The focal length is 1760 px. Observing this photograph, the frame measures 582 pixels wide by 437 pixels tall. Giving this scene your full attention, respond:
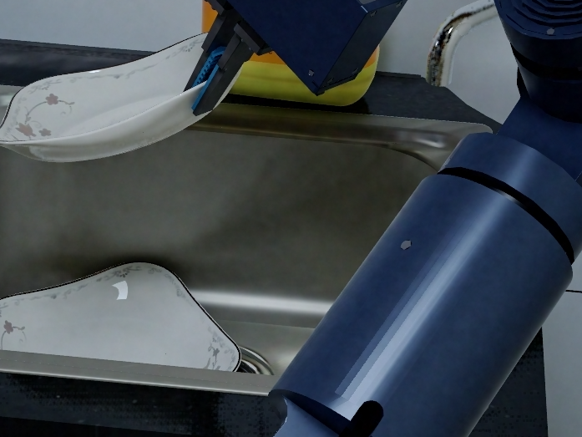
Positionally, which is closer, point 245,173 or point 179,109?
point 179,109

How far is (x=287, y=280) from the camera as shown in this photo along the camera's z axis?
4.963 ft

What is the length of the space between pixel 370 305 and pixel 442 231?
1.82 inches

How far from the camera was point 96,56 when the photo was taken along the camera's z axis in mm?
1521

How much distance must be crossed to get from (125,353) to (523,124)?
68.3cm

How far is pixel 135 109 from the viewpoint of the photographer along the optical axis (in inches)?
50.82

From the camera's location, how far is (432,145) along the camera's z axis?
1437mm

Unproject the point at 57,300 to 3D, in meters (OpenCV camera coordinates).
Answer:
(-0.197, 0.069, 1.483)

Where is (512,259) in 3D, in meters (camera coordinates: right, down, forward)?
(0.095, 0.018, 0.763)

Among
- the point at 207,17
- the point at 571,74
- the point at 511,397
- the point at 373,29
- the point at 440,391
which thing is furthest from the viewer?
the point at 207,17

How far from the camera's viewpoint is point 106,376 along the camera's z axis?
1162mm

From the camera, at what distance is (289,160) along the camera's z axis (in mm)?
1454

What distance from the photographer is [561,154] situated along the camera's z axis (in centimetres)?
81.1

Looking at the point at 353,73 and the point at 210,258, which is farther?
the point at 210,258

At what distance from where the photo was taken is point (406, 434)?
0.734 m

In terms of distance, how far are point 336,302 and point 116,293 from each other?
0.739 metres

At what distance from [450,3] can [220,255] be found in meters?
0.287
